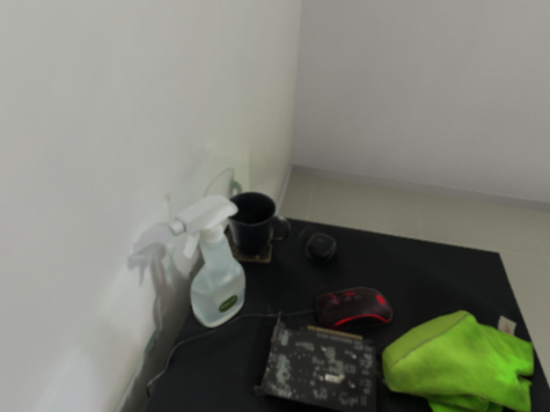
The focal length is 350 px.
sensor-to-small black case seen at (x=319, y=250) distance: 26 in
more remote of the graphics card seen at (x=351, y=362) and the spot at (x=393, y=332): the spot at (x=393, y=332)
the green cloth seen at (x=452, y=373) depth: 19 in
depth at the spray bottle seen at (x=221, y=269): 20 in
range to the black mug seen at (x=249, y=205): 27 in
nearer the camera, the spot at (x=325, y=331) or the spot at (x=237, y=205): the spot at (x=325, y=331)
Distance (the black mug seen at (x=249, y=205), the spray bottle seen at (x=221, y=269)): 8 in
